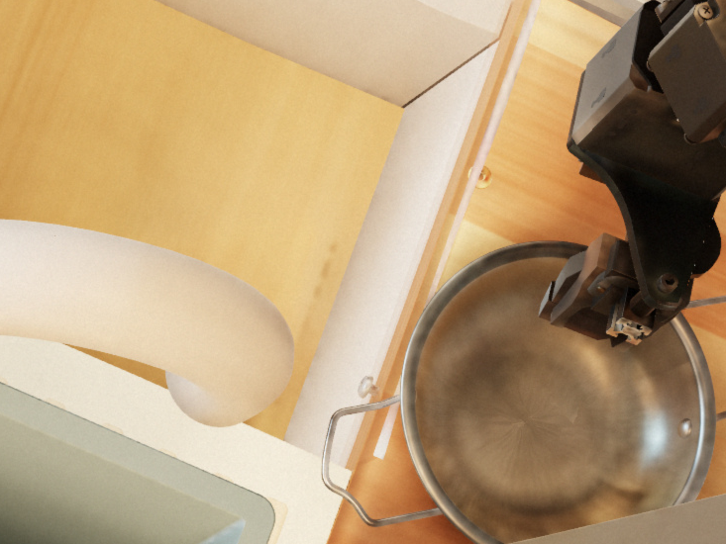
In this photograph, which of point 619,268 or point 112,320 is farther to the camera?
point 619,268

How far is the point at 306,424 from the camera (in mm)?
1226

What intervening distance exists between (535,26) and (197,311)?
0.312 metres

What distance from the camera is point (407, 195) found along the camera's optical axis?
1.229 meters

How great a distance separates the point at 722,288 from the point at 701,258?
0.330ft

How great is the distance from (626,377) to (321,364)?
0.369ft

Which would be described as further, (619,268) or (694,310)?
(694,310)

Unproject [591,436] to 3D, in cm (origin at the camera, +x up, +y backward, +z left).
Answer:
(-4.8, -117.3, -6.7)

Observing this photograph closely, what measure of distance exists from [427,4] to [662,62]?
6.65 inches

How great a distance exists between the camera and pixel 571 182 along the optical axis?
1.188 metres

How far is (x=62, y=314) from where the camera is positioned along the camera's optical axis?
900mm

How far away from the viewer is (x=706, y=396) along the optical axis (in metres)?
1.155

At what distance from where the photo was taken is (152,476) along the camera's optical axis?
0.943m

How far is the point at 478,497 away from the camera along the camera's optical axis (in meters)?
1.156

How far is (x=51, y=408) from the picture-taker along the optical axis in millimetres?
938

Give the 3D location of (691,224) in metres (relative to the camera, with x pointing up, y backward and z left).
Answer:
(0.013, -1.091, -0.090)

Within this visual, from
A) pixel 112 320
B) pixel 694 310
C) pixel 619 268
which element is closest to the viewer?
pixel 112 320
